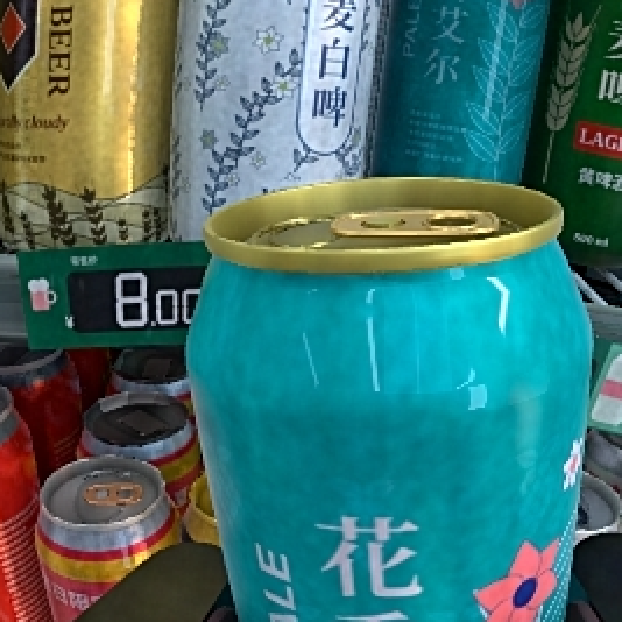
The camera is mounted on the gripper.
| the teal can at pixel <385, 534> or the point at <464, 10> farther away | the point at <464, 10> |
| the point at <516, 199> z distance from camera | 124 mm |
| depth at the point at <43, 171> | 226 mm |
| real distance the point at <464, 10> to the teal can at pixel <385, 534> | 229 mm |
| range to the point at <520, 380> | 92 mm |
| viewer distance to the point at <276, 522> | 102 mm |
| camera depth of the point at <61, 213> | 231 mm |
